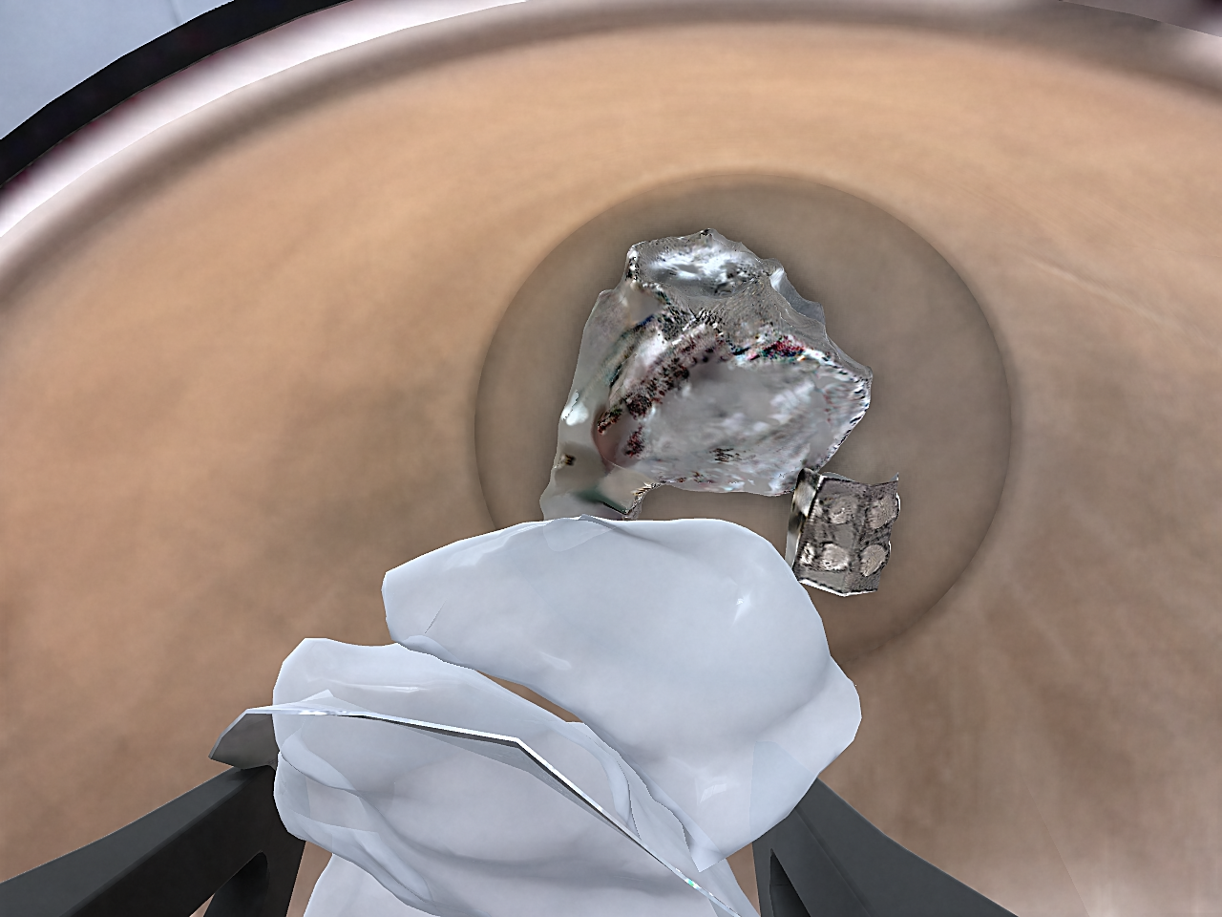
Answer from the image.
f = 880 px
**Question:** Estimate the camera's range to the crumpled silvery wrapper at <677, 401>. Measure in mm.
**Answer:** 288 mm from the camera.

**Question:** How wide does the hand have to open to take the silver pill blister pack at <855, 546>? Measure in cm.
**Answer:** Best guess: 3.5 cm.

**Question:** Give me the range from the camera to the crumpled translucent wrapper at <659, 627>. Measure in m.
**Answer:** It's about 0.091 m away.

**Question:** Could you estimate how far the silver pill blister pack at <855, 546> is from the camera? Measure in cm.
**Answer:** Approximately 29.9 cm.

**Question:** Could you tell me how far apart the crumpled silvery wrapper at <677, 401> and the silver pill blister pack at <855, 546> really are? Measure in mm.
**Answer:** roughly 79 mm

